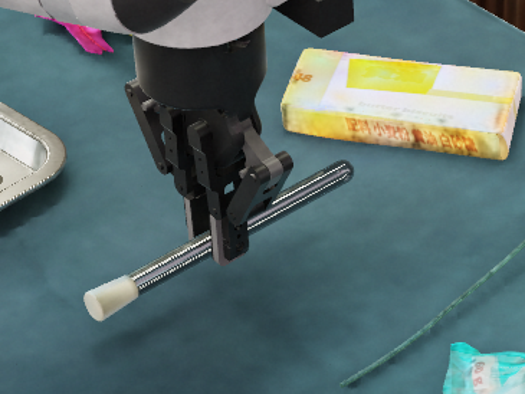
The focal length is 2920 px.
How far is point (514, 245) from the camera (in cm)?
179.4
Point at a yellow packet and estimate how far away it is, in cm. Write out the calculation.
Location: (320, 98)
Endpoints: (286, 87), (516, 117)
Size in pixels = √((516 − 286)² + (117 − 87)²) = 232 px
True size ≈ 15.1 cm
Distance = focal length × true size / size in pixels = 2920 × 15.1 / 232 = 190.1 cm
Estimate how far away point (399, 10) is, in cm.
200.7
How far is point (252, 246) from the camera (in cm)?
179.3
